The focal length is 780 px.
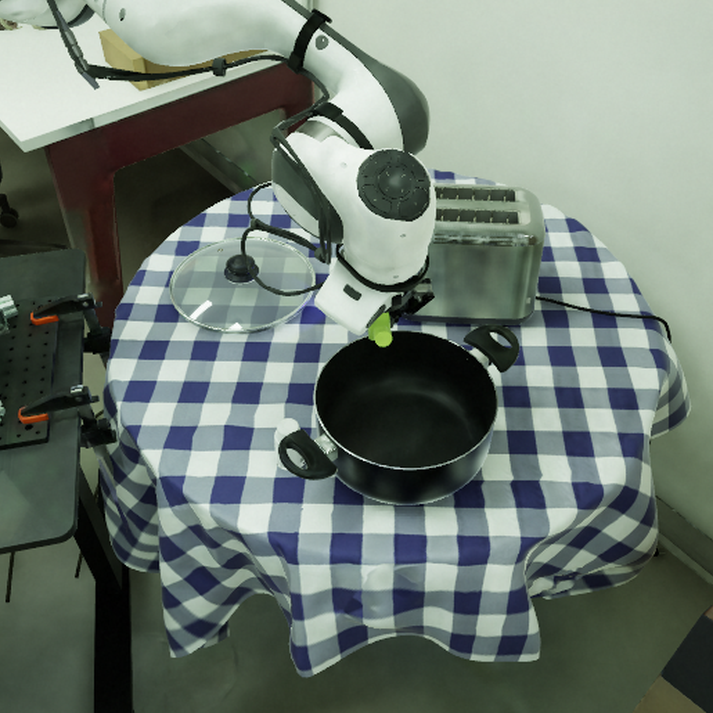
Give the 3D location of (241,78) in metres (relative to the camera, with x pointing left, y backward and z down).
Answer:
(0.288, -1.946, -0.699)

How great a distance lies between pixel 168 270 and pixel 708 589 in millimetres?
1366

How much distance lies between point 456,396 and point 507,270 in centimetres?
21.3

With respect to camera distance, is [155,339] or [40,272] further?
[40,272]

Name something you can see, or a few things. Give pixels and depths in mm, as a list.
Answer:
- black pot [381,436]: 1114 mm

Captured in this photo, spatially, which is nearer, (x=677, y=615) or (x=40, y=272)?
(x=40, y=272)

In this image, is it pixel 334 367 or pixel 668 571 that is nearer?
pixel 334 367

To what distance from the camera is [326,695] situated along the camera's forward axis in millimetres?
1600

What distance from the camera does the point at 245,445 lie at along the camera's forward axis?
43.60 inches

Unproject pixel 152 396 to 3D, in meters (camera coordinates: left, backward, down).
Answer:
(0.304, -1.170, 0.060)

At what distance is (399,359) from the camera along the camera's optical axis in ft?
3.794

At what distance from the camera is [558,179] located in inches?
62.63

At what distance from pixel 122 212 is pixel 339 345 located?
1.780 metres

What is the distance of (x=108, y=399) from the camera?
1207 mm

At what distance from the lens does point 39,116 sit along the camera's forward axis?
1.747m

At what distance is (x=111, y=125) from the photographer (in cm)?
179.4

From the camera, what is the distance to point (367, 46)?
6.177 feet

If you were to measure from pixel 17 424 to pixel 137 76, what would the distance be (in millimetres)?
553
